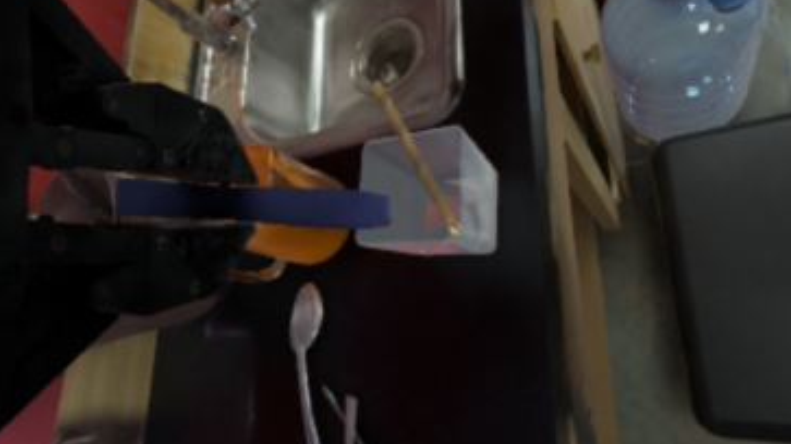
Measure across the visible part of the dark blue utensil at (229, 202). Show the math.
Real size ≈ 12.3 cm
Edges: (115, 196), (389, 212)
Size in pixels = √((389 - 115)² + (212 - 196)²) = 274 px
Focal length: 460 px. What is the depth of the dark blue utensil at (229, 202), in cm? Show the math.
Distance = focal length · real size / size in pixels = 460 · 12.3 / 274 = 20.6 cm
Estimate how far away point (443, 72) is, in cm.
40.0
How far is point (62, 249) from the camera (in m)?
0.096
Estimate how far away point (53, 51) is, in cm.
10.2
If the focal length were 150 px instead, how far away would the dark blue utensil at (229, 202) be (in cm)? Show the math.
Distance = focal length · real size / size in pixels = 150 · 12.3 / 274 = 6.7 cm
